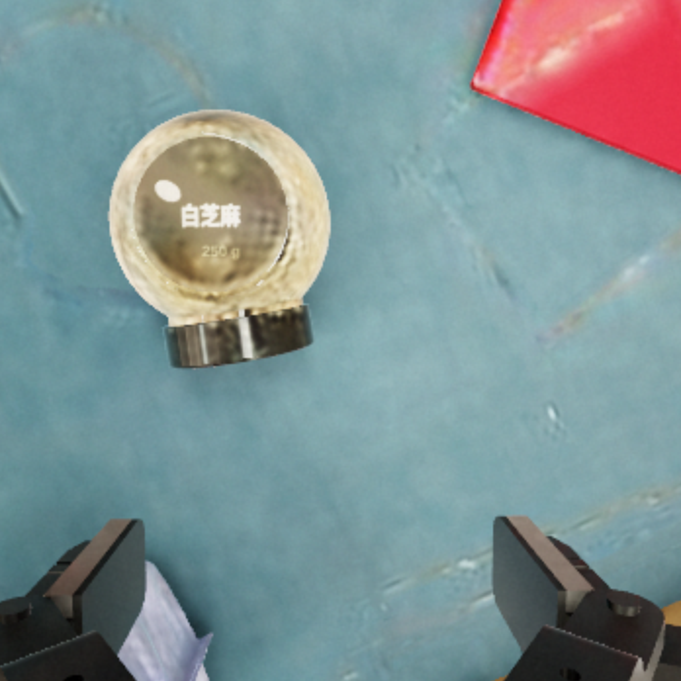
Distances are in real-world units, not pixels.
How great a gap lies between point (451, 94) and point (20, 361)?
0.833 feet

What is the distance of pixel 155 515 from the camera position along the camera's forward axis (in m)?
0.30

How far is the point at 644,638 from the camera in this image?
0.09 meters

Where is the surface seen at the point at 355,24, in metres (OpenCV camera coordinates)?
(0.007, -0.155, 0.286)

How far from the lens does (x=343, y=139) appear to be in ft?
0.95

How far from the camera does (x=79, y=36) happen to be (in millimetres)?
277

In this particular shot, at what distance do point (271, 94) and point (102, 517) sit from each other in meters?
0.23

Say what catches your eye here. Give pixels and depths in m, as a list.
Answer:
- round jar [177, 233]: 0.221 m

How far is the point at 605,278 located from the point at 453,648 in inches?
8.49

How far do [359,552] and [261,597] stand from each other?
0.189 feet

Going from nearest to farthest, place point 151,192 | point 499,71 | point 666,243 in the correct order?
point 151,192 < point 499,71 < point 666,243

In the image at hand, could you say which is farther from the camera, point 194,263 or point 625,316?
point 625,316

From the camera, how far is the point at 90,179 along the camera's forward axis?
284 mm

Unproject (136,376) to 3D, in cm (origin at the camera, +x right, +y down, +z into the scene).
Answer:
(-10.4, 1.8, 29.6)

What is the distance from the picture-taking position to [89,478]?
30.0cm

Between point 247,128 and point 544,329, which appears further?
point 544,329

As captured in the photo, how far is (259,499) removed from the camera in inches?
12.10

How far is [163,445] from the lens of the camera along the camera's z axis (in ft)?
0.99
